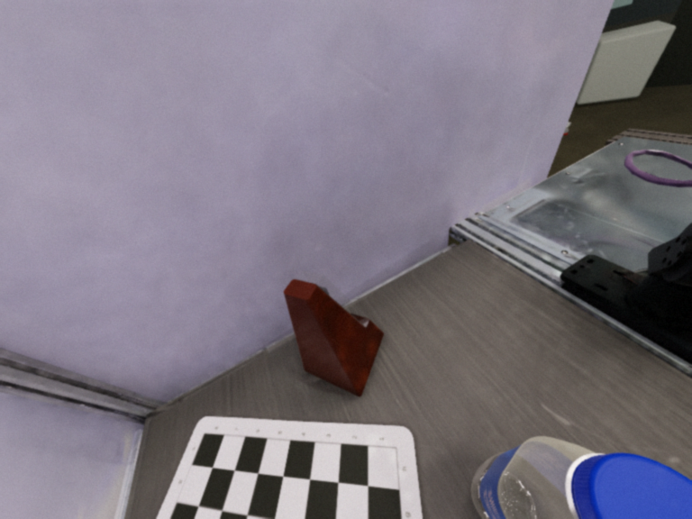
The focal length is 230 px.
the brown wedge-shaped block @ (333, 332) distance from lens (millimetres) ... 275
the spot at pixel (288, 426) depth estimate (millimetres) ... 325
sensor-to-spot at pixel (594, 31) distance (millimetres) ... 388
